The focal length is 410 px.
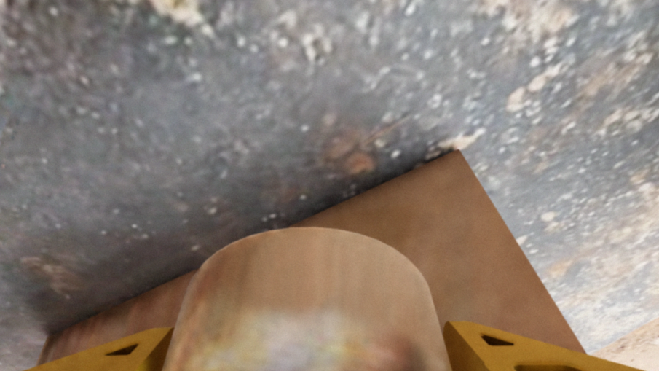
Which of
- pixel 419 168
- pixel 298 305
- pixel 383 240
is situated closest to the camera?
pixel 298 305

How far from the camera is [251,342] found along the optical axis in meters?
0.060

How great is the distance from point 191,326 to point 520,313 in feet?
0.438

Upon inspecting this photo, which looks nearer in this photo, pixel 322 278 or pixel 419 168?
pixel 322 278

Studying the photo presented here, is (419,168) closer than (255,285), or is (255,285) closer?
(255,285)

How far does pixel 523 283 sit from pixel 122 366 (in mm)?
149

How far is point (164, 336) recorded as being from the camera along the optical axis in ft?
0.262

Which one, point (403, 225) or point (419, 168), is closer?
point (403, 225)

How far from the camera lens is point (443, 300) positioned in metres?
0.176

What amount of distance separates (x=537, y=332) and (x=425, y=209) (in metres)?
0.078

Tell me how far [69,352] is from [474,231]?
0.273 m

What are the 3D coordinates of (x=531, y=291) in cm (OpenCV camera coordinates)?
(7.8, 4.1, 16.2)

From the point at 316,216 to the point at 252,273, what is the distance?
0.581 feet

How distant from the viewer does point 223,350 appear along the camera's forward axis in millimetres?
61

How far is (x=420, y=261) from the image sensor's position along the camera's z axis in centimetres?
19.4

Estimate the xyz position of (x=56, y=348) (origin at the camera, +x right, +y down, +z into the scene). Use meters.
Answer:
(-0.193, 0.115, 0.283)

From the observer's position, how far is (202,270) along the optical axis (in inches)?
3.17

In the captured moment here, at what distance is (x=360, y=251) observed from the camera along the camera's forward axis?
0.075m

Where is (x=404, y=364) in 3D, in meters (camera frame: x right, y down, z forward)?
(0.011, 0.027, 0.062)

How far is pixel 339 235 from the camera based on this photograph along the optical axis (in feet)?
0.252

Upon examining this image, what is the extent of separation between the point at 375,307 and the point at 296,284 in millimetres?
13

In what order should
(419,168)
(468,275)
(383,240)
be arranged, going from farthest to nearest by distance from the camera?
(419,168) > (383,240) > (468,275)

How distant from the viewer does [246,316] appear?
0.210 feet
